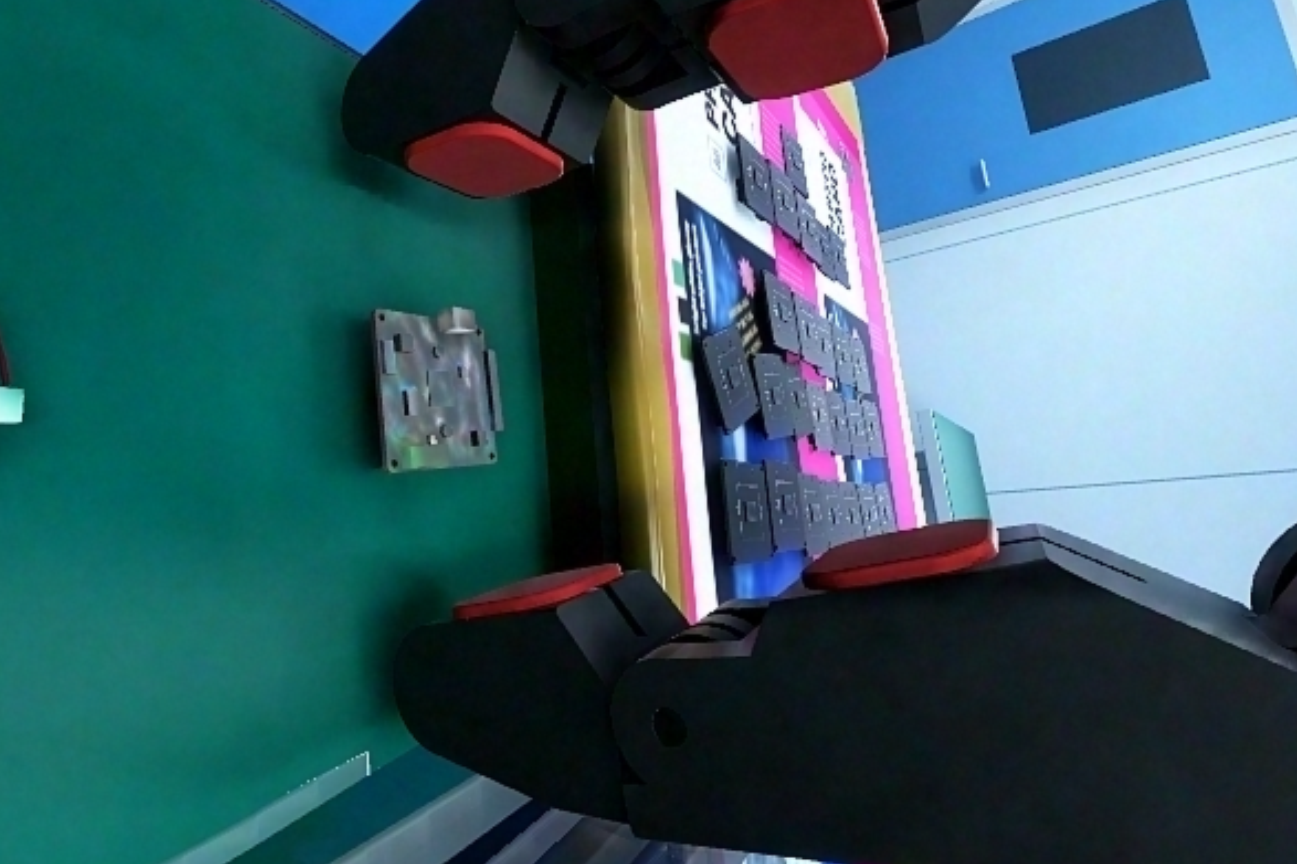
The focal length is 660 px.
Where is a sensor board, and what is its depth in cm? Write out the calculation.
Position in the image: (739, 538)
Opposite edges: (746, 461), (746, 562)
Size in the image = 562 − 461 = 101 px
Physical size ≈ 3.8 cm
Distance from the camera = focal length × physical size / size in the image = 660 × 3.8 / 101 = 24.8 cm
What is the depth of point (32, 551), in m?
0.105
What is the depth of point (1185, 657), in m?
0.072
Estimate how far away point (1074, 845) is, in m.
0.076
